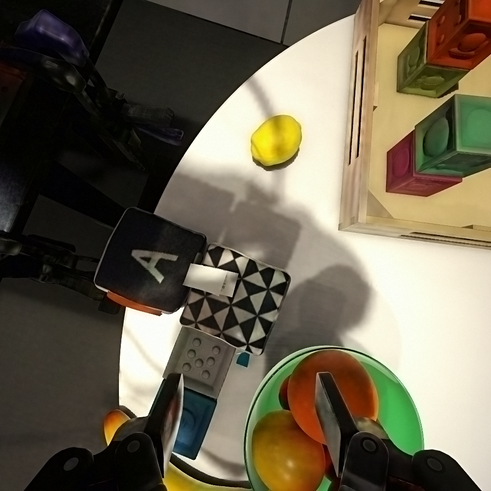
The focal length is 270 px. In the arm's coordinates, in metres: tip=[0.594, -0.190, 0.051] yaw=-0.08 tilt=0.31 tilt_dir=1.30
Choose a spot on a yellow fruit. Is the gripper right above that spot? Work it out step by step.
Yellow fruit: pixel (264, 141)
Spot straight below the gripper: (242, 342)
Offset right in the image: about 0.026 m
Offset up in the image: about 0.201 m
Image right, in the arm's axes = (cos(yaw), sin(yaw)) = (cos(-0.08), sin(-0.08)) = (0.997, -0.080)
Image up, in the arm's axes = (-sin(yaw), cos(yaw)) = (0.080, 0.997)
Move = offset right * image right + offset up * image up = 0.026 * (0.997, -0.080) + 0.201 * (0.080, 0.997) = (0.042, 0.198) m
Target = tip + move = (0.594, -0.190) + (0.042, 0.198) = (0.636, 0.008) m
Distance to move = sqrt(0.042^2 + 0.198^2) = 0.202 m
Lined up (within 0.02 m)? 0.202 >= 0.02, so no
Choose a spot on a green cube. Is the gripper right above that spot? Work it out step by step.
Green cube: pixel (438, 146)
Spot straight below the gripper: (242, 342)
Offset right in the image: about 0.184 m
Offset up in the image: about 0.177 m
Image right, in the arm's axes = (cos(yaw), sin(yaw)) = (cos(-0.08), sin(-0.08)) = (0.997, -0.080)
Image up, in the arm's axes = (-sin(yaw), cos(yaw)) = (0.080, 0.997)
Move = offset right * image right + offset up * image up = 0.184 * (0.997, -0.080) + 0.177 * (0.080, 0.997) = (0.198, 0.162) m
Target = tip + move = (0.594, -0.190) + (0.198, 0.162) = (0.792, -0.028) m
Distance to move = sqrt(0.198^2 + 0.162^2) = 0.256 m
Lined up (within 0.02 m)? 0.256 >= 0.02, so no
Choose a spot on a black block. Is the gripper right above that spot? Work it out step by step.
Black block: pixel (166, 271)
Spot straight below the gripper: (242, 342)
Offset right in the image: about -0.066 m
Offset up in the image: about 0.061 m
Image right, in the arm's axes = (cos(yaw), sin(yaw)) = (cos(-0.08), sin(-0.08)) = (0.997, -0.080)
Image up, in the arm's axes = (-sin(yaw), cos(yaw)) = (0.080, 0.997)
Move = offset right * image right + offset up * image up = -0.066 * (0.997, -0.080) + 0.061 * (0.080, 0.997) = (-0.061, 0.066) m
Target = tip + move = (0.594, -0.190) + (-0.061, 0.066) = (0.533, -0.124) m
Distance to move = sqrt((-0.061)^2 + 0.066^2) = 0.090 m
Lined up (within 0.02 m)? 0.090 >= 0.02, so no
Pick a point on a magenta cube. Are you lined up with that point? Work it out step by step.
Magenta cube: pixel (403, 159)
Spot straight below the gripper: (242, 342)
Offset right in the image: about 0.184 m
Offset up in the image: about 0.186 m
Image right, in the arm's axes = (cos(yaw), sin(yaw)) = (cos(-0.08), sin(-0.08)) = (0.997, -0.080)
Image up, in the arm's axes = (-sin(yaw), cos(yaw)) = (0.080, 0.997)
Move = offset right * image right + offset up * image up = 0.184 * (0.997, -0.080) + 0.186 * (0.080, 0.997) = (0.198, 0.171) m
Target = tip + move = (0.594, -0.190) + (0.198, 0.171) = (0.792, -0.019) m
Distance to move = sqrt(0.198^2 + 0.171^2) = 0.262 m
Lined up (within 0.02 m)? 0.262 >= 0.02, so no
